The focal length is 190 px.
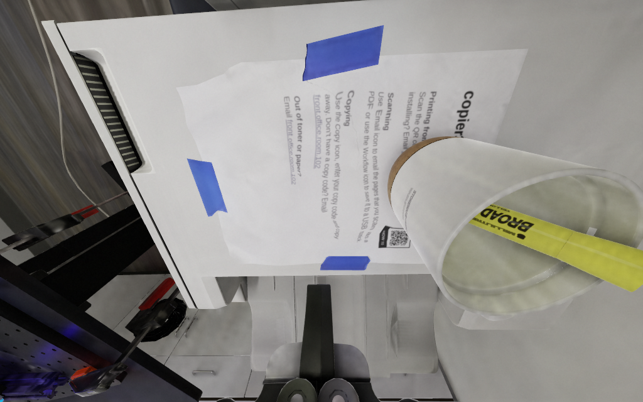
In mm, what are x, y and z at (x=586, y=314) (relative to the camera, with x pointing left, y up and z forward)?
(-546, -233, 399)

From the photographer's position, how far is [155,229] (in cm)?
23.5

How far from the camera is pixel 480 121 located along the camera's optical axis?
17.1 centimetres

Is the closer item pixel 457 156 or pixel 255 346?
pixel 457 156

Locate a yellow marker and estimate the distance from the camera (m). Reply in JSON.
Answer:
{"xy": [513, 231], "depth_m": 0.110}

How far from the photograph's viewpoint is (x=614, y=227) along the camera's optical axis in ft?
0.30

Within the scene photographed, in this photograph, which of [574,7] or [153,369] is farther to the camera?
[153,369]

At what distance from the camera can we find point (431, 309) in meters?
0.36

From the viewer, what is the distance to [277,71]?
6.25 inches

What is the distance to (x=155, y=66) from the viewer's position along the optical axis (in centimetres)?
16.0

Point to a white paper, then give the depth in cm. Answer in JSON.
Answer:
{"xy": [309, 206], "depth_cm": 21.4}

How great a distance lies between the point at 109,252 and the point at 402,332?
60.6 centimetres

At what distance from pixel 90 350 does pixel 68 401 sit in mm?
254

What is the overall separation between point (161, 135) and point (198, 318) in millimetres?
1399

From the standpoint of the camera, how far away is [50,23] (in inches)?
5.97

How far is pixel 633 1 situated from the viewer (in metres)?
0.14

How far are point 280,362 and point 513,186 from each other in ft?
0.36

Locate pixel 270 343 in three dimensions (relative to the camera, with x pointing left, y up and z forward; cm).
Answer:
(9.6, -27.1, 37.0)

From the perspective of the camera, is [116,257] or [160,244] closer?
[160,244]
